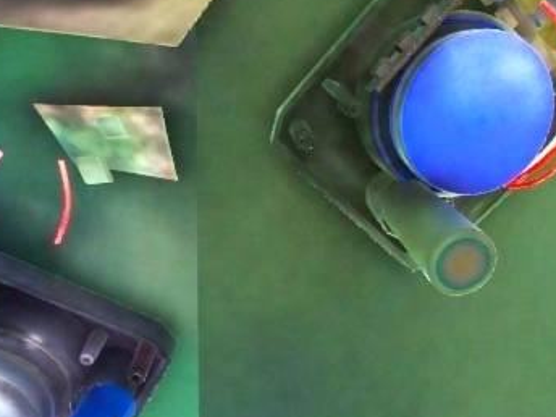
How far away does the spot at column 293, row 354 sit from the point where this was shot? 23.3 centimetres
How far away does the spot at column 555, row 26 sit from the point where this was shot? 14.9 centimetres
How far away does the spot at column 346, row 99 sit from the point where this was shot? 16.0 centimetres
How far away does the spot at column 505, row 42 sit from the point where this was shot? 14.6 centimetres
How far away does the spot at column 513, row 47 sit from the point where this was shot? 14.6 centimetres
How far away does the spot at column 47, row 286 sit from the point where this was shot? 20.3 centimetres
